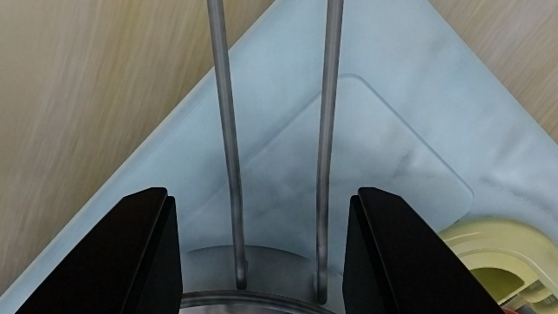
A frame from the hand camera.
Pick the farther one: the metal pot near (x=256, y=288) or the spot at (x=329, y=81). -> the metal pot near (x=256, y=288)
Determine whether the spot at (x=263, y=4) is positioned farther from the camera than the spot at (x=551, y=199). True or false? -> true
how far away is the spot at (x=249, y=240) from the camera in this shot
Answer in cm. No need to be exact. -> 14 centimeters
Determine whether the spot at (x=63, y=132) is positioned at a distance of less than 10 centimeters from the camera. True or false? -> false
Determine the distance from the spot at (x=329, y=81) to the metal pot near (x=256, y=288). Answer in cm. No need to be exact. -> 6 centimeters
Tell me how far into the scene the spot at (x=105, y=154) sits, measured from the camera. Answer in cm. No need to be exact. -> 23 centimeters
